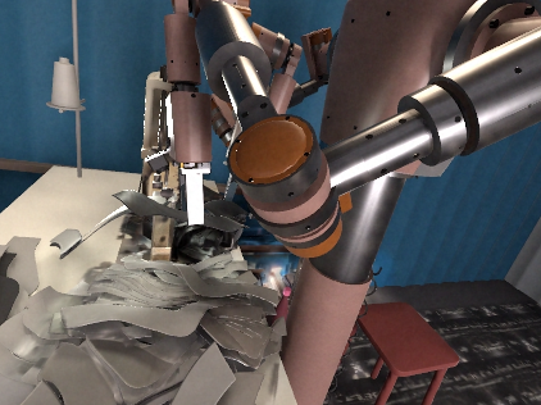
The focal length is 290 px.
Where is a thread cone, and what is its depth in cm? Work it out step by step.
Pixel: (64, 82)
Endpoints: (66, 57), (66, 107)
Size in pixels = 107 - 57 = 50 px
Physical size ~ 12.9 cm
Depth = focal length * physical size / size in pixels = 290 * 12.9 / 50 = 74.8 cm
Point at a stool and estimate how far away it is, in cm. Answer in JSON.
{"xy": [408, 353], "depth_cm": 101.2}
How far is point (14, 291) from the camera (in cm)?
51.1
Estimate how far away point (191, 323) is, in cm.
41.1
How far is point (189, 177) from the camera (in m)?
0.387
